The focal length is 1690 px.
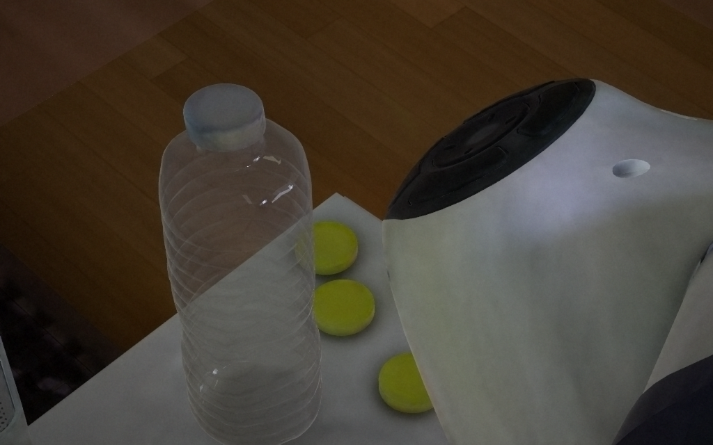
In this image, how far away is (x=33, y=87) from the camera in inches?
74.62

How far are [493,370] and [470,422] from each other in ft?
0.075

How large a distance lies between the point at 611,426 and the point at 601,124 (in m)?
0.082

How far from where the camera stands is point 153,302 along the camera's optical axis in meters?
1.675

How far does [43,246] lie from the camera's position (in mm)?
1730

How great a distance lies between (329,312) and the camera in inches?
33.17

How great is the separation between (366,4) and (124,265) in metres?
0.472

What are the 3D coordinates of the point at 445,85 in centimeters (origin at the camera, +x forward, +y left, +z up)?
(187.9, -9.9, 15.2)

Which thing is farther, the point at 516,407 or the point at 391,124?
the point at 391,124

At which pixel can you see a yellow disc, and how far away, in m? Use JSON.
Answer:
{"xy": [333, 316], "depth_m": 0.841}

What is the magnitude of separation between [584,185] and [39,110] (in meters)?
1.487

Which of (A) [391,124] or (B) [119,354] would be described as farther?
(A) [391,124]

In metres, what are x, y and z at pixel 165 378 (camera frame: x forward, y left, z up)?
(0.825, 0.093, -0.076)

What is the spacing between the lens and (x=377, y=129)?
1.834 metres

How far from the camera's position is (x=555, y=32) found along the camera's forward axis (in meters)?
1.936

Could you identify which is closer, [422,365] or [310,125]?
[422,365]

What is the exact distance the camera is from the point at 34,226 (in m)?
1.750

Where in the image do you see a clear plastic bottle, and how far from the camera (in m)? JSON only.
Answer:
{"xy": [267, 395], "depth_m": 0.756}

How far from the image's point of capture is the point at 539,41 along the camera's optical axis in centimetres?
192.6
